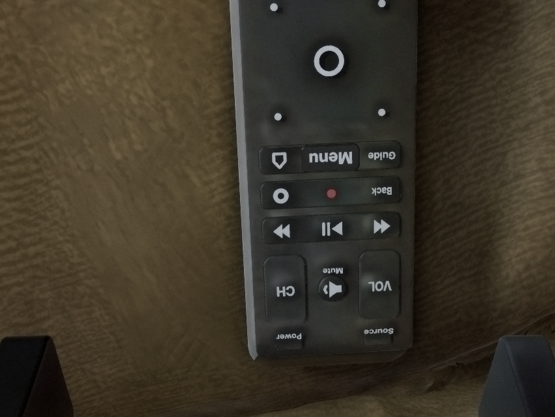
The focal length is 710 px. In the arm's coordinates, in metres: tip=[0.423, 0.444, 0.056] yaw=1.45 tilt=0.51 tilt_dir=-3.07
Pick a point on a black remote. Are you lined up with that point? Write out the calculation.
Black remote: pixel (345, 274)
Where the gripper would land: (305, 247)
Offset right in the image ~ 0.011 m
Offset up in the image ~ -0.007 m
Image right, in the arm's axes = (cos(yaw), sin(yaw)) = (cos(1.45), sin(1.45)) = (0.121, 0.993)
Image up, in the arm's axes = (-sin(yaw), cos(yaw)) = (-0.993, 0.121)
Move = offset right * image right + offset up * image up = 0.011 * (0.121, 0.993) + (-0.007) * (-0.993, 0.121) = (0.008, 0.010) m
Target = tip + move = (0.423, 0.444) + (0.008, 0.010) = (0.431, 0.454) m
Length of the move = sqrt(0.008**2 + 0.010**2) = 0.013 m
Lined up (within 0.02 m)? 0.013 < 0.02, so yes
